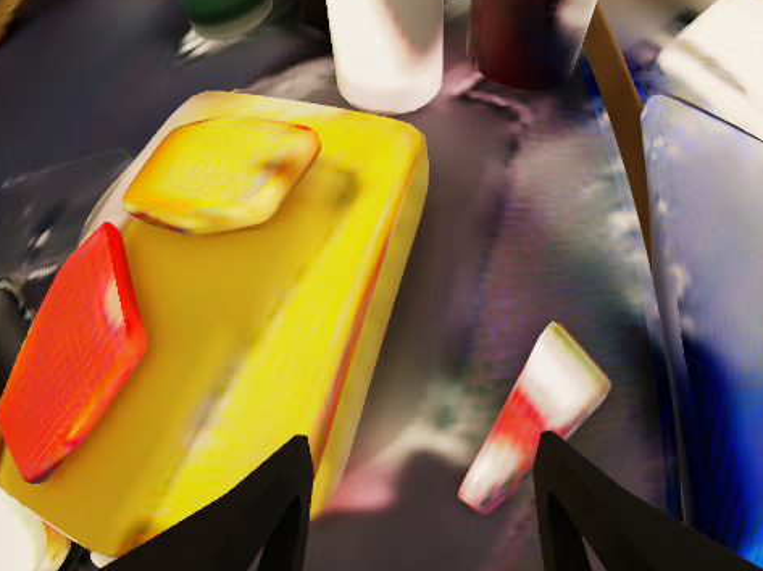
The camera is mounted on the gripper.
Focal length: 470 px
Input: What movement along the gripper's own three axes takes its tips to pixel 254,457?
Output: 52 mm left, 18 mm down, 15 mm forward.
Input: Teleop check — nudging the hand 21 mm forward, would it still be short of pixel 29,410? Yes or no?
Output: No.
Input: Is it a move to the right to line the TCP up with pixel 29,410? Yes or no?
Output: No.
